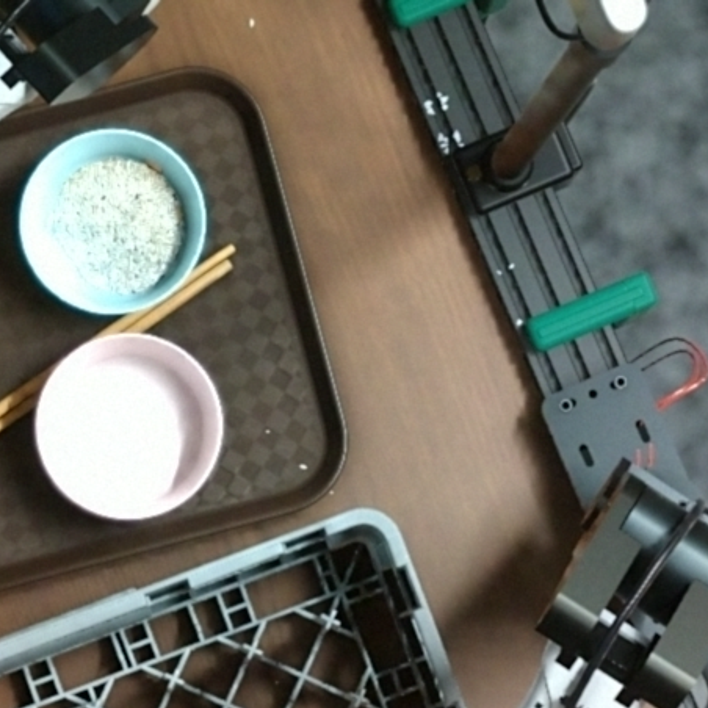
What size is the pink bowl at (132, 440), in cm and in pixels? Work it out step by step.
Real size ~ 12.0 cm
Edges: (36, 426), (222, 426)
Size in pixels = 222 - 36 = 186 px
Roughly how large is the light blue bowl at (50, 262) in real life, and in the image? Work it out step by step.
Real size ~ 11.9 cm
Edges: (20, 221), (204, 221)
Size in pixels = 204 - 20 = 184 px
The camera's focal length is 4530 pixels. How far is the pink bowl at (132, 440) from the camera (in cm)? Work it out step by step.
Depth = focal length * real size / size in pixels = 4530 * 12.0 / 186 = 292.3 cm
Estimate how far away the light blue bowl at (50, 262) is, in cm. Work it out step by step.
Depth = focal length * real size / size in pixels = 4530 * 11.9 / 184 = 293.0 cm
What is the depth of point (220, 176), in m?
2.972
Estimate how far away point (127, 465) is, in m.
2.957
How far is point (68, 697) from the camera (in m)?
2.935
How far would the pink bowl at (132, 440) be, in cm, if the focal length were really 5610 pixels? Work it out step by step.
Depth = focal length * real size / size in pixels = 5610 * 12.0 / 186 = 361.9 cm
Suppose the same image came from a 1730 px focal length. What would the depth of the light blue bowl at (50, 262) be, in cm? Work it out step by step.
Depth = focal length * real size / size in pixels = 1730 * 11.9 / 184 = 111.9 cm
